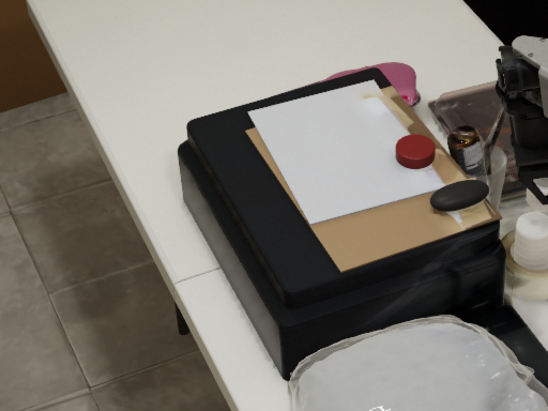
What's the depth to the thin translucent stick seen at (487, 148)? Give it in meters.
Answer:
2.25 meters
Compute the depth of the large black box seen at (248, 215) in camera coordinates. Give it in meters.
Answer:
2.12 meters
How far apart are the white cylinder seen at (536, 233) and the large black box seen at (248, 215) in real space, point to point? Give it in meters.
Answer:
0.41 meters
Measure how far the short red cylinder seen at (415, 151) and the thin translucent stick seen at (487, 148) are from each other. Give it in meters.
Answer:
0.15 meters
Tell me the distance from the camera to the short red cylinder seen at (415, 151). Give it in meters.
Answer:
2.17 meters
